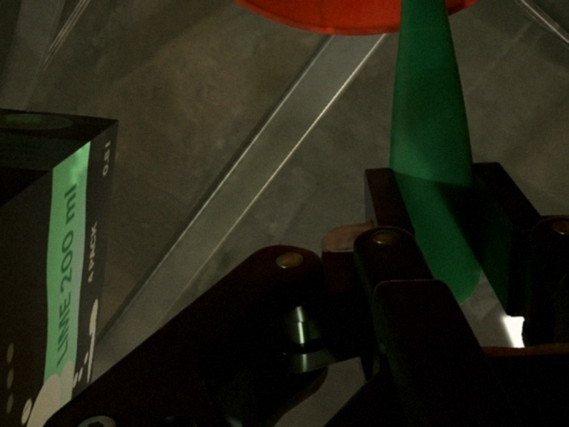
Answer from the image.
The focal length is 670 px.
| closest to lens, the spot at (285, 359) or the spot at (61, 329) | spot at (285, 359) |
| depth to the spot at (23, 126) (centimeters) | 20.8 |
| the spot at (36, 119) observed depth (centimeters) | 21.7 |
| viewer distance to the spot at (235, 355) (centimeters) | 10.4 |
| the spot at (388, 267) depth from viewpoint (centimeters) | 11.5 |
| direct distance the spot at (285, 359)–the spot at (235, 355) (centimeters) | 2.2 |
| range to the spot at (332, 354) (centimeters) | 12.5 |
